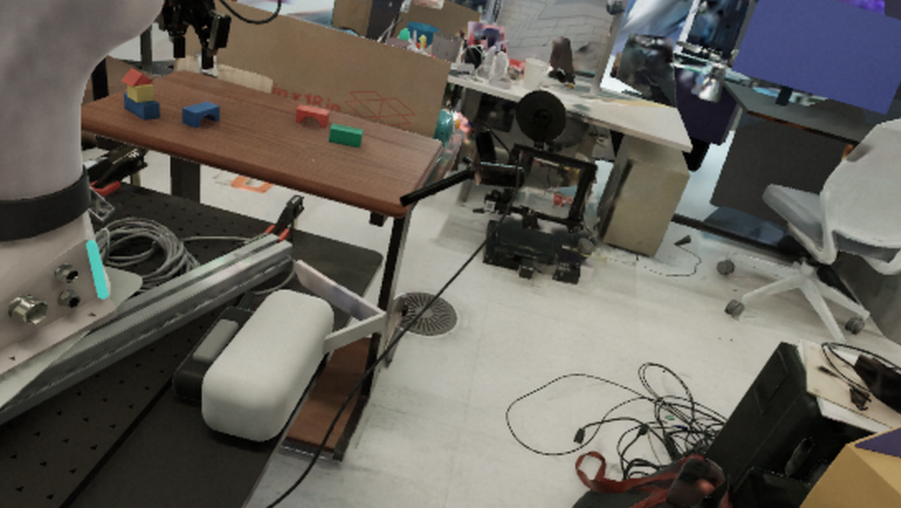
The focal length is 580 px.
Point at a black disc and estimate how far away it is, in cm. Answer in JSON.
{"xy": [546, 108], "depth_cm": 206.8}
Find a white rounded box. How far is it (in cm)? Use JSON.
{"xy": [265, 369], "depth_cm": 56.0}
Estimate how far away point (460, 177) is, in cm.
83.7
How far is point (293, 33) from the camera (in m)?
1.269
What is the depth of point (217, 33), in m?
0.993
